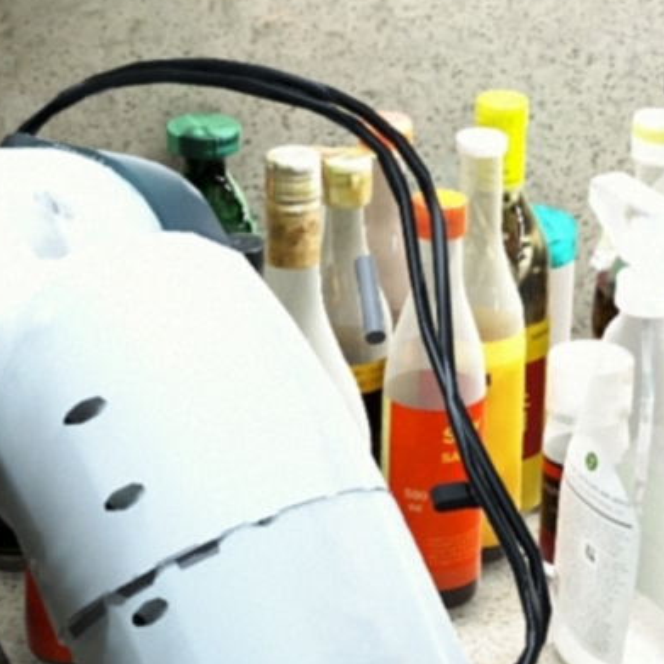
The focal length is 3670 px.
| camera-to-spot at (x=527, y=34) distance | 2.28 m |
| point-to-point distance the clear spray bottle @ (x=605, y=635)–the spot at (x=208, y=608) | 0.96 m |
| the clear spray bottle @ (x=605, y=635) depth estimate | 2.00 m |
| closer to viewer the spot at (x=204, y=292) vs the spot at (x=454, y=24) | the spot at (x=204, y=292) |
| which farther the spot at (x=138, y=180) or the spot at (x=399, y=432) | the spot at (x=399, y=432) |
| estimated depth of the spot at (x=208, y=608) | 1.07 m |
